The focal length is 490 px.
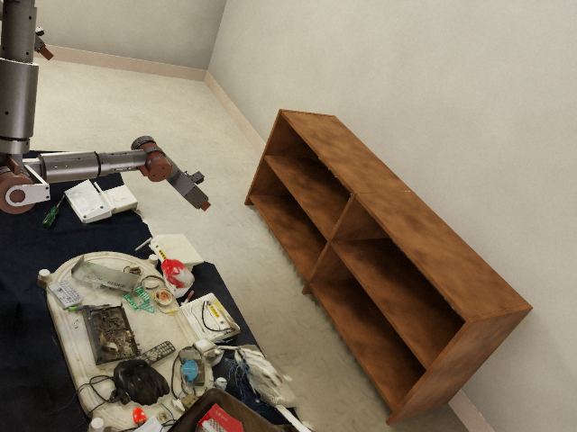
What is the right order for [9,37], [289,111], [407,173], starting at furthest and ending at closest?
1. [289,111]
2. [407,173]
3. [9,37]

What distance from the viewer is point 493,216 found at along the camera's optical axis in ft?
6.423

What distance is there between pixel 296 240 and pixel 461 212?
0.872m

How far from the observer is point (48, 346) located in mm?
1692

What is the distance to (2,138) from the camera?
81.3cm

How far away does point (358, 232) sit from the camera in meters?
2.254

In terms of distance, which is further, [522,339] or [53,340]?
[522,339]

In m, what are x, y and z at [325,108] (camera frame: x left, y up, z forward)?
(-0.215, 0.620, 2.808)

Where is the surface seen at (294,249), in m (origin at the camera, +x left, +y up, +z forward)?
(-0.030, -0.174, 2.517)

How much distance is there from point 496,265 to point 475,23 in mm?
991

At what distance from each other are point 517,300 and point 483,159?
57.2 centimetres

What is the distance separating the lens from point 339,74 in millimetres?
2705

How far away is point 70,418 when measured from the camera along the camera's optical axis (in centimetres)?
152.5

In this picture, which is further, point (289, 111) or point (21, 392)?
point (289, 111)

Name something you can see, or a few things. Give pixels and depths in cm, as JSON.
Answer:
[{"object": "black remote control", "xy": [161, 351], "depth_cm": 178.4}, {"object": "white router", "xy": [97, 209], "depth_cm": 227.8}]

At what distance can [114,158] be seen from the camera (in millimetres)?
1016

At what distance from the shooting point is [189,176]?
130.4 centimetres

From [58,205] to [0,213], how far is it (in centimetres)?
23.4
